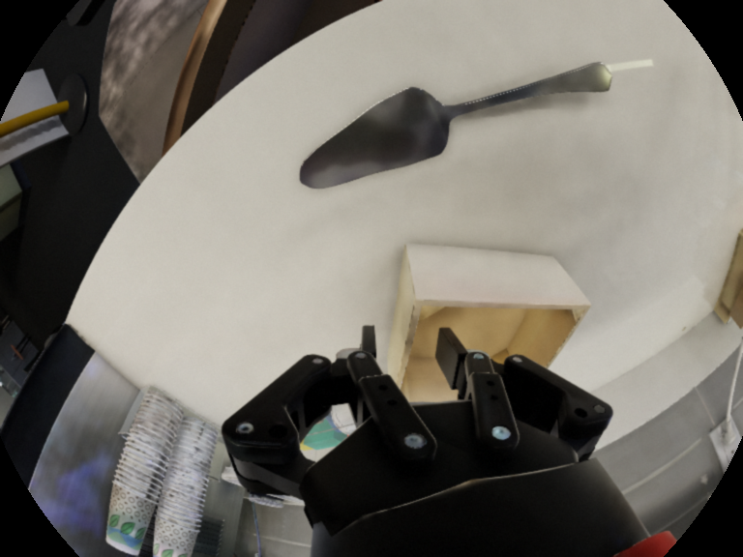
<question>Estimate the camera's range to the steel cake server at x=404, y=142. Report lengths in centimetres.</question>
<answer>15.4cm</answer>
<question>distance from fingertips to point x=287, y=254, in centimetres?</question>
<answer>10.9cm</answer>
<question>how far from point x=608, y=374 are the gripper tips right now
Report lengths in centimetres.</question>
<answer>44.3cm</answer>
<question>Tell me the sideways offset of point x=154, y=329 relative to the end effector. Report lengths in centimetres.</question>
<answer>left by 28.9cm</answer>
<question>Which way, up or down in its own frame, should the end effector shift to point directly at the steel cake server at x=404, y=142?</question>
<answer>up</answer>
